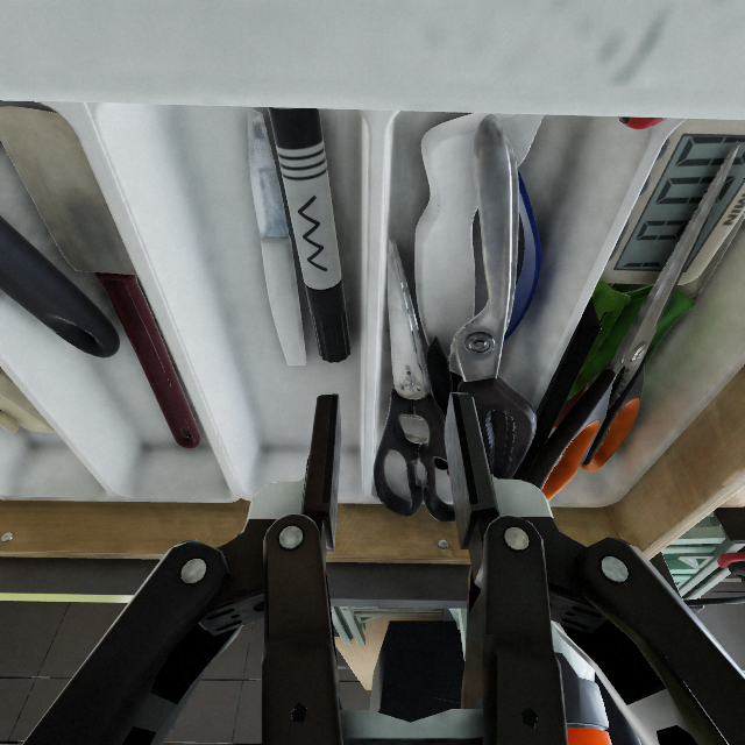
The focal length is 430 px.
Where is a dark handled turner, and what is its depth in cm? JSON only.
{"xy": [30, 279], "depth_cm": 19.6}
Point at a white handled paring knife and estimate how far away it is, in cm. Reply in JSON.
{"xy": [267, 201], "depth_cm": 20.1}
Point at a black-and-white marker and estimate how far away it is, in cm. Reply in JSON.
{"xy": [299, 128], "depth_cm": 16.6}
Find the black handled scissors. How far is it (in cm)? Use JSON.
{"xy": [483, 341], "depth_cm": 20.8}
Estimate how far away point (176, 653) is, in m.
0.095
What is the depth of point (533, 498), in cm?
10.2
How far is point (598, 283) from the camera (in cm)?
21.7
